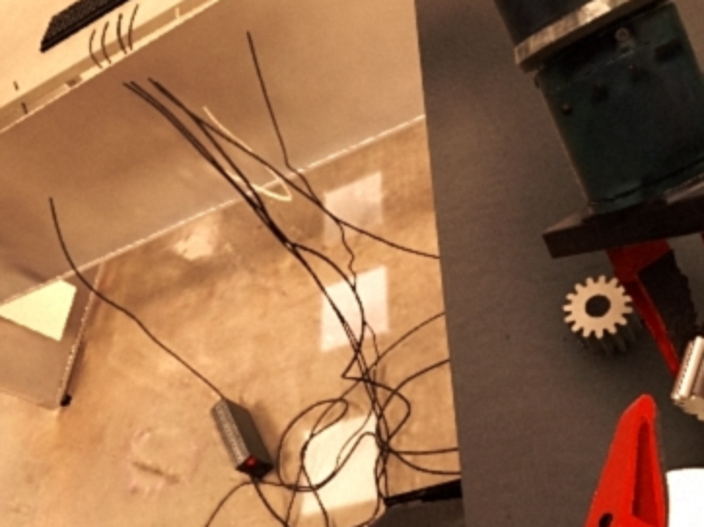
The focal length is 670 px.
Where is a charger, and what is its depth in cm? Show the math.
Position in the image: (251, 444)
Opposite edges: (223, 398), (260, 480)
Apparent span = √((260 - 223)² + (480 - 398)²) = 90 px
Actual span ≈ 22.7 cm
Distance = focal length × actual span / apparent span = 670 × 22.7 / 90 = 169.0 cm
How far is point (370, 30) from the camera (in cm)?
119.7
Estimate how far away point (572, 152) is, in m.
0.257
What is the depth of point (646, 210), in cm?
24.2
